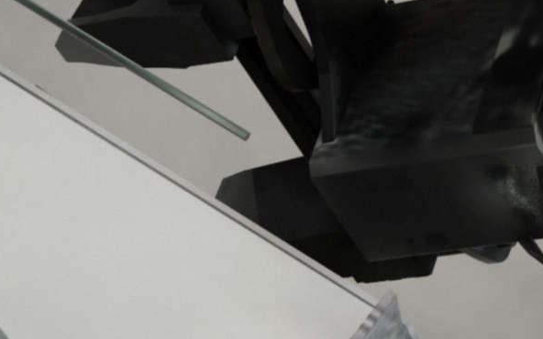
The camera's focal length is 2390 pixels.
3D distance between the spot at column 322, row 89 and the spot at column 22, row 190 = 5.9 cm
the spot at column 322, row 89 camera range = 45.1 cm
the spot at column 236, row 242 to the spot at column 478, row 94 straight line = 5.2 cm
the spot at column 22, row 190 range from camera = 44.8 cm
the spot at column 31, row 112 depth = 45.6 cm
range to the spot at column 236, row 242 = 44.0 cm
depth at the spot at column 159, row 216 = 44.3 cm
